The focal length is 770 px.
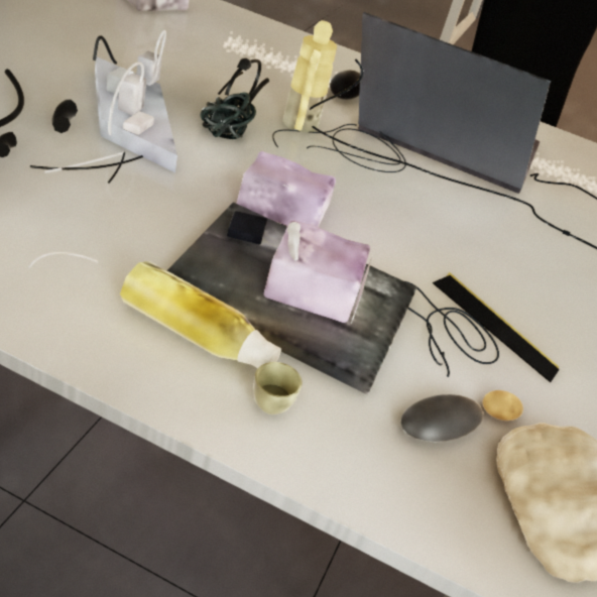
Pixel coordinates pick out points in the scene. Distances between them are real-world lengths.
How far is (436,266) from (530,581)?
20.30 inches

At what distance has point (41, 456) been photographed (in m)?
1.65

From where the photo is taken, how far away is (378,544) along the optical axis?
78.6 cm

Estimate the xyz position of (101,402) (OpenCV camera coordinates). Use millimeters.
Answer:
(-216, 114, 848)

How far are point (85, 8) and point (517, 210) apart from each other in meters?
0.99

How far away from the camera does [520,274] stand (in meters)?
1.21

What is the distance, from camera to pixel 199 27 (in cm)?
167.9

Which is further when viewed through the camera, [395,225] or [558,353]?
[395,225]

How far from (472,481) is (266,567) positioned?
80.9cm

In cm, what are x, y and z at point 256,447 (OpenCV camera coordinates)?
(-4.6, 16.2, 84.5)

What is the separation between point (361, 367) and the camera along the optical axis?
0.95 metres

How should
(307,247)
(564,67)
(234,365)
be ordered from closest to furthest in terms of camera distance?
(234,365) < (307,247) < (564,67)

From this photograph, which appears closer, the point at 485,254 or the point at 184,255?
the point at 184,255

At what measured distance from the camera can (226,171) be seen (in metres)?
1.26

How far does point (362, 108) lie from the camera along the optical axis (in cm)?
142.5

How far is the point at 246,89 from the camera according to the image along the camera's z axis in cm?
150.1

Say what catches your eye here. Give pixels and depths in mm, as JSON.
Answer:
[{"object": "open laptop", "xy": [439, 92], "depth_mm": 1325}]

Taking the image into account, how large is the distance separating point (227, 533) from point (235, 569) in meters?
0.08
